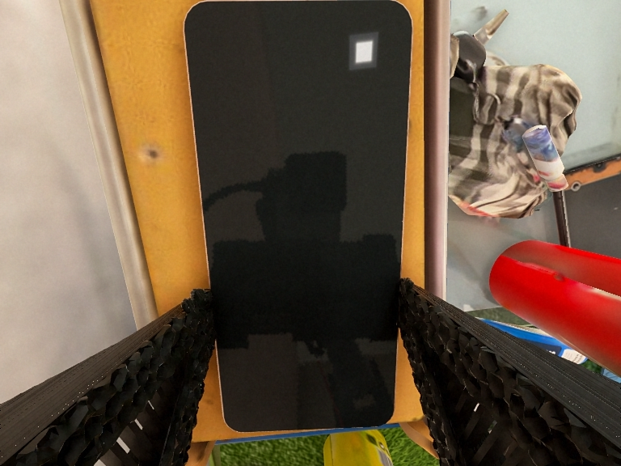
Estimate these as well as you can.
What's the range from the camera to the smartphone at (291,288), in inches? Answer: 3.7 inches
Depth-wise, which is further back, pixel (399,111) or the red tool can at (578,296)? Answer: the red tool can at (578,296)
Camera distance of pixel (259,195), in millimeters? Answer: 87 millimeters
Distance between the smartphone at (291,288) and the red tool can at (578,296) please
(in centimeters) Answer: 18.2 centimeters
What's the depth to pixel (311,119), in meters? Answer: 0.083 meters
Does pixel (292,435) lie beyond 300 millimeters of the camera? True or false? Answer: false
